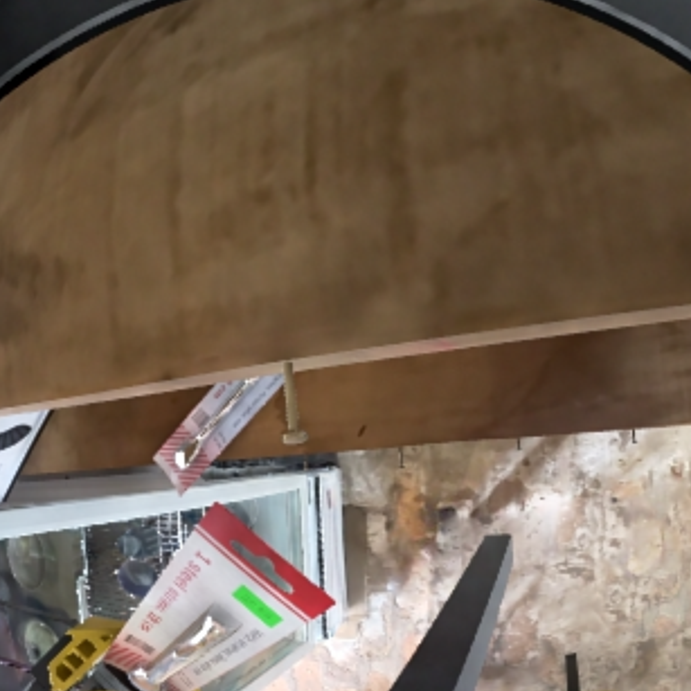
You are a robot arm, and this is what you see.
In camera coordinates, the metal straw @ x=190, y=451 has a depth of 55 centimeters.
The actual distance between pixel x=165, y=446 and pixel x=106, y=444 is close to 9 centimeters.
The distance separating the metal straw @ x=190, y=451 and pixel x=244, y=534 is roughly 39 centimeters.
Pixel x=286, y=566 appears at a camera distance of 18 centimeters.
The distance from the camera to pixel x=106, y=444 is 60 centimeters.
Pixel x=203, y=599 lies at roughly 21 centimeters from the camera.
